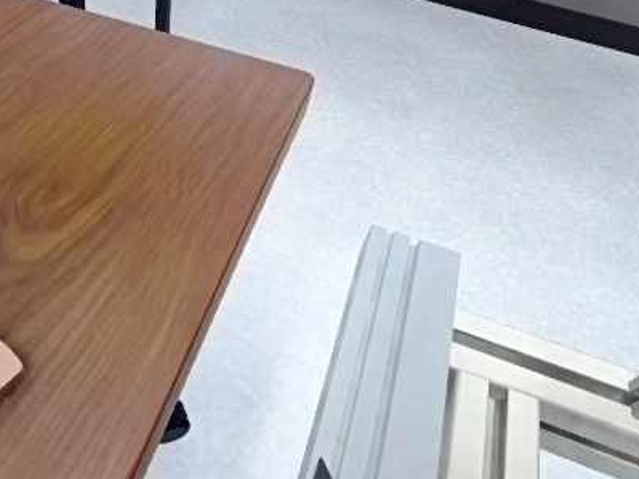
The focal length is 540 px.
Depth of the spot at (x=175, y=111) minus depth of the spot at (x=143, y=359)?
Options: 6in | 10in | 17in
6in
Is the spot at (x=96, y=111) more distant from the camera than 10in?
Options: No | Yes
Yes
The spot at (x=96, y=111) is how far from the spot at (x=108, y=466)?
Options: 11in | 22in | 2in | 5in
11in
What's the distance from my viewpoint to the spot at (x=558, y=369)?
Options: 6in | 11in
11in
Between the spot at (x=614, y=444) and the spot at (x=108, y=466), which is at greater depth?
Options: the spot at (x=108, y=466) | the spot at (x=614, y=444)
the spot at (x=614, y=444)
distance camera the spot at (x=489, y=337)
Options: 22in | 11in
11in
